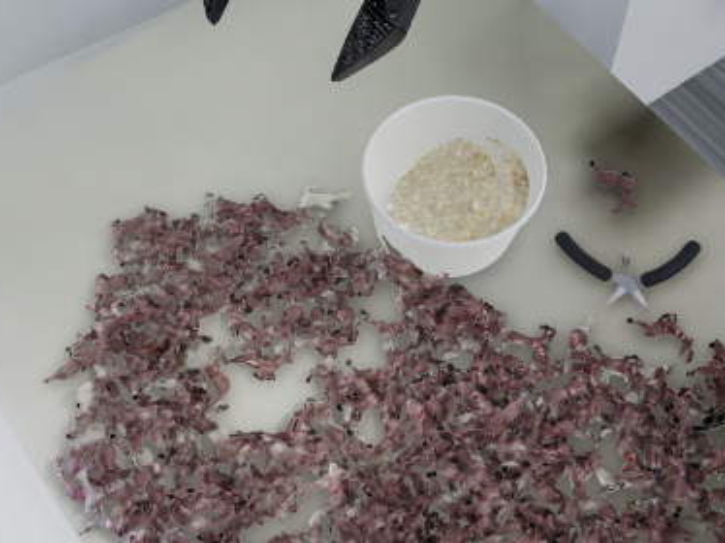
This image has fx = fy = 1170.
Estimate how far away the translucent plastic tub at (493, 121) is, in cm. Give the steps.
Actual size: about 14.7 cm
Edge pixels: (401, 251), (498, 106)
Apparent size = sqrt((498 - 401)^2 + (251 - 106)^2) = 174 px
Depth = focal length * actual size / apparent size = 1170 * 14.7 / 174 = 98.8 cm
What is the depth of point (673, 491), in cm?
84.4
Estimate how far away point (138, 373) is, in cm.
90.5
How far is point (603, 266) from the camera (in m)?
0.949
